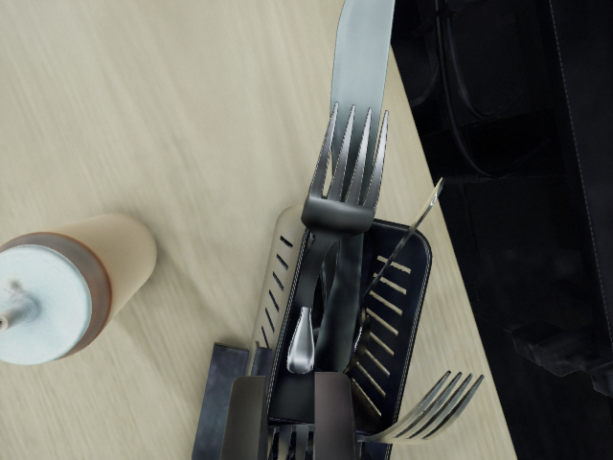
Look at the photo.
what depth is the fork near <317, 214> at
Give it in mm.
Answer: 218 millimetres
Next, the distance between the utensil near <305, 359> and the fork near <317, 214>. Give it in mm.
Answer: 120 millimetres
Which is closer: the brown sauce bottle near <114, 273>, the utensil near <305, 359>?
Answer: the brown sauce bottle
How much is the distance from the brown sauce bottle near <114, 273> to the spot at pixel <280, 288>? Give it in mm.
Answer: 81 millimetres
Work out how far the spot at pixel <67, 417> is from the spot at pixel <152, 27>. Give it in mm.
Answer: 239 millimetres
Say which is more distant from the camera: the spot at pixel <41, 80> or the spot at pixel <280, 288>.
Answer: the spot at pixel <41, 80>
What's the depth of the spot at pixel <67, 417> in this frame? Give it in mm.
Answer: 346 millimetres
